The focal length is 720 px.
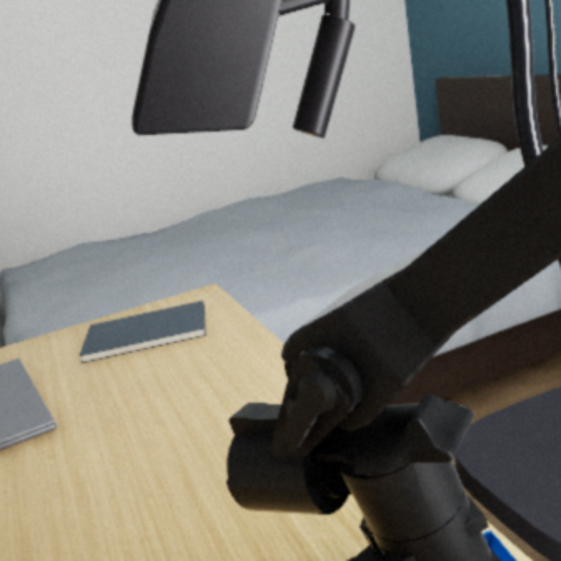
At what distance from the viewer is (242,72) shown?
29.1cm

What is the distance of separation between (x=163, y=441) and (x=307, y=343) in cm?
61.2

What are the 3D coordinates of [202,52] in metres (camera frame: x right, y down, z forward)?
(-0.028, -0.082, 0.284)

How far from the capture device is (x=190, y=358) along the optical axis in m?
1.143

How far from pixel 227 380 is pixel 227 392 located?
1.51 inches

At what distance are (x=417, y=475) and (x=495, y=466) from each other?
94.8 cm

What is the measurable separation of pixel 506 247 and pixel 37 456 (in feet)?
2.641

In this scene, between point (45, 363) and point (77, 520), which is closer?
point (77, 520)

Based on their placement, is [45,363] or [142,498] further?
[45,363]

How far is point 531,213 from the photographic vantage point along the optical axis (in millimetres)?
269

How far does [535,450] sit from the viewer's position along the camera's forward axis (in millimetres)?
1235

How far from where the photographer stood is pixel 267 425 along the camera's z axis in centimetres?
40.6

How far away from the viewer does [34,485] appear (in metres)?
0.865

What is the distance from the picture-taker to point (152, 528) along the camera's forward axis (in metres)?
0.731

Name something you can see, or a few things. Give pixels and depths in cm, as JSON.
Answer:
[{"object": "laptop", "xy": [5, 408], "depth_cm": 106.1}, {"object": "notebook", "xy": [177, 328], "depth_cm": 124.1}]

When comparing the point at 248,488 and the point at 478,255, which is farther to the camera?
the point at 248,488

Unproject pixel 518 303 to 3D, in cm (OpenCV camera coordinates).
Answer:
(69.7, 7.3, 207.8)

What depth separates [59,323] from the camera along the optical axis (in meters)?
2.109
